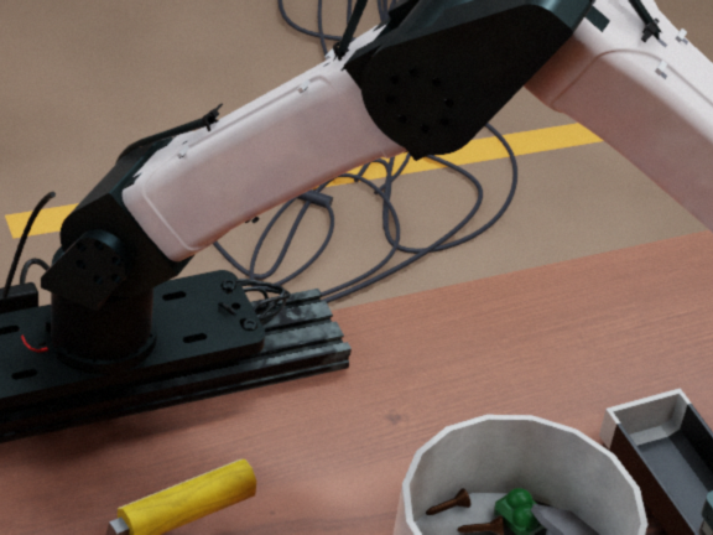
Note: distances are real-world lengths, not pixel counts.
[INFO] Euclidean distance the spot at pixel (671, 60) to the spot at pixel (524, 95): 1.89 metres
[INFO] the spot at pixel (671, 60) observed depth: 0.94 metres
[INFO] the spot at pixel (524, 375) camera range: 1.33 metres
